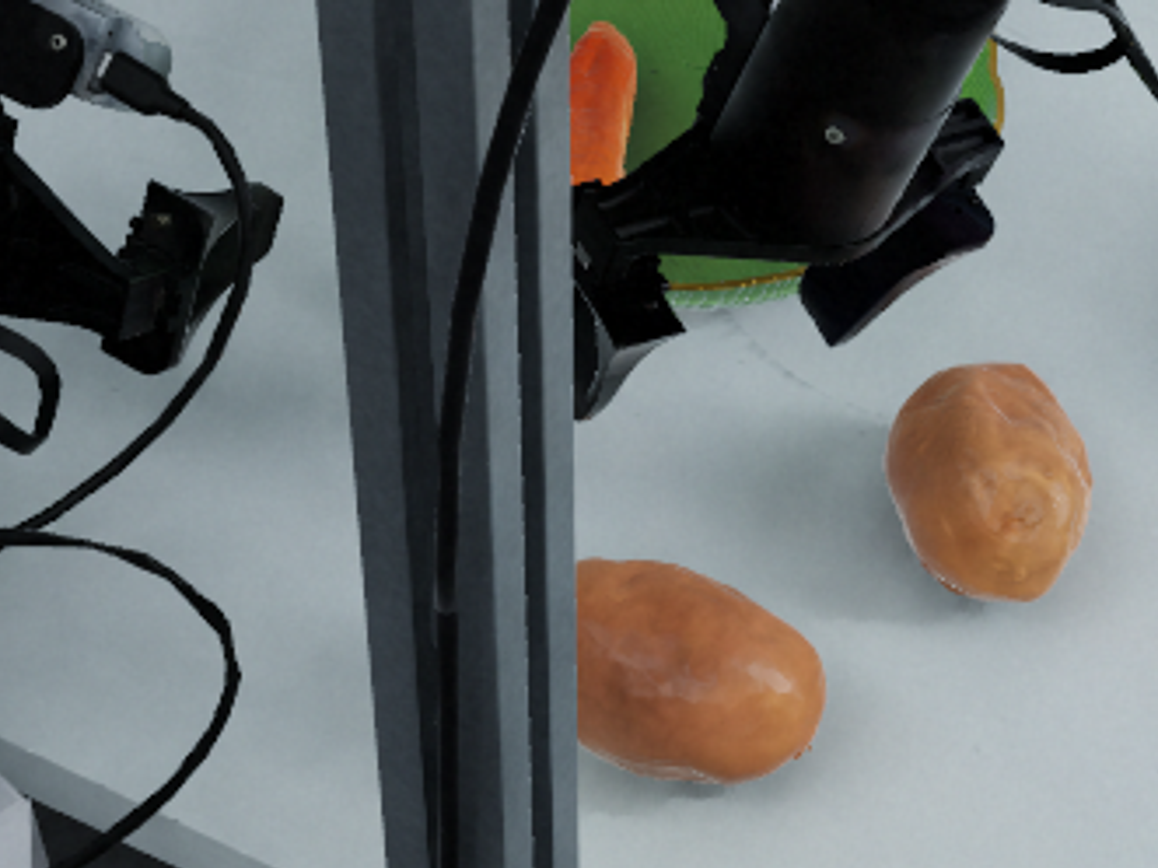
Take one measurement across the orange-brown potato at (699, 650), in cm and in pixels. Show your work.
True size ~ 6.2 cm
Endpoints: (693, 780), (704, 574)
Size in pixels = sqrt((704 - 693)**2 + (780 - 574)**2) = 206 px
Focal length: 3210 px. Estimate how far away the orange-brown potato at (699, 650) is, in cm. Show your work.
Distance from the camera = focal length * true size / size in pixels = 3210 * 6.2 / 206 = 96.6 cm
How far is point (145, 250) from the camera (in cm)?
91.8
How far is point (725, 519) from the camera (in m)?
1.069
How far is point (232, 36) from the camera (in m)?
1.239
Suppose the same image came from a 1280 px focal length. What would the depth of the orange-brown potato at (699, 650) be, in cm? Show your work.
Distance from the camera = focal length * true size / size in pixels = 1280 * 6.2 / 206 = 38.5 cm
